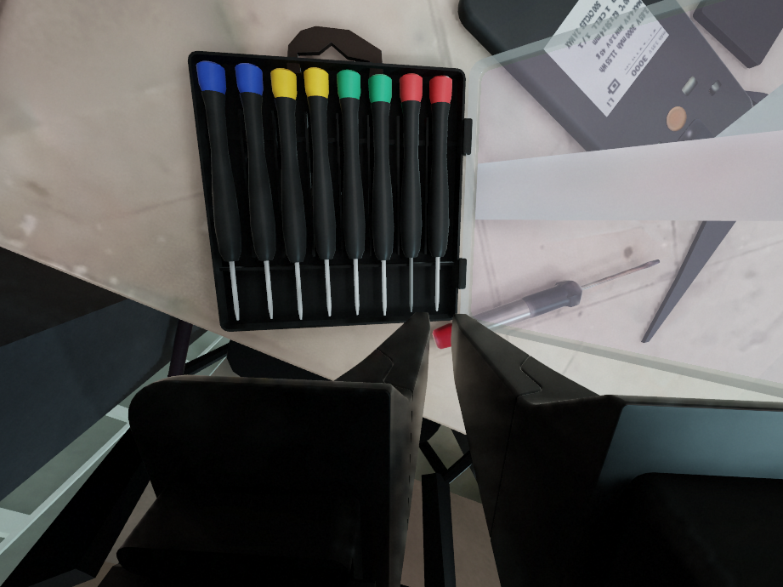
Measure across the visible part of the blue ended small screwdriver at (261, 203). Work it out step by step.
Physical size ~ 11.0 cm
Edges: (248, 63), (272, 317)
Apparent size = sqrt((272 - 248)**2 + (317 - 63)**2) = 255 px
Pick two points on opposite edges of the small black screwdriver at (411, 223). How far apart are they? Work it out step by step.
Physical size ~ 11.0 cm
Edges: (411, 73), (411, 312)
Apparent size = 312 - 73 = 239 px
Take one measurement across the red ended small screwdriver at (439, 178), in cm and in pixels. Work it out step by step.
Physical size ~ 10.9 cm
Edges: (438, 307), (440, 75)
Apparent size = sqrt((440 - 438)**2 + (307 - 75)**2) = 232 px
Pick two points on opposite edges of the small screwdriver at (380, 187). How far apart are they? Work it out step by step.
Physical size ~ 10.7 cm
Edges: (379, 74), (382, 308)
Apparent size = sqrt((382 - 379)**2 + (308 - 74)**2) = 234 px
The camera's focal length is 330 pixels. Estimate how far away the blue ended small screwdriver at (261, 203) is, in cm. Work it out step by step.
Distance from the camera = focal length * physical size / apparent size = 330 * 11.0 / 255 = 14.2 cm
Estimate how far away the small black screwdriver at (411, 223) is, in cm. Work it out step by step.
Distance from the camera = focal length * physical size / apparent size = 330 * 11.0 / 239 = 15.2 cm
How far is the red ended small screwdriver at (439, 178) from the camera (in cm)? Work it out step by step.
Distance from the camera = focal length * physical size / apparent size = 330 * 10.9 / 232 = 15.5 cm
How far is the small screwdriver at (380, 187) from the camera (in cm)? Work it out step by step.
Distance from the camera = focal length * physical size / apparent size = 330 * 10.7 / 234 = 15.1 cm
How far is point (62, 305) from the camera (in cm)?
22.1
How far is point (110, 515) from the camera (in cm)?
26.0
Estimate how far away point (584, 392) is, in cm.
5.7
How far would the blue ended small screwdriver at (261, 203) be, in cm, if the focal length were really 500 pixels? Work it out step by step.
Distance from the camera = focal length * physical size / apparent size = 500 * 11.0 / 255 = 21.6 cm
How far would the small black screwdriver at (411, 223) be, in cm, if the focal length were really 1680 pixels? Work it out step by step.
Distance from the camera = focal length * physical size / apparent size = 1680 * 11.0 / 239 = 77.3 cm
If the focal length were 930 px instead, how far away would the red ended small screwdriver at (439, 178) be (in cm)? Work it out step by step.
Distance from the camera = focal length * physical size / apparent size = 930 * 10.9 / 232 = 43.7 cm
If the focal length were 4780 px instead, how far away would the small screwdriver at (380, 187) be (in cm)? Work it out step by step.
Distance from the camera = focal length * physical size / apparent size = 4780 * 10.7 / 234 = 218.6 cm
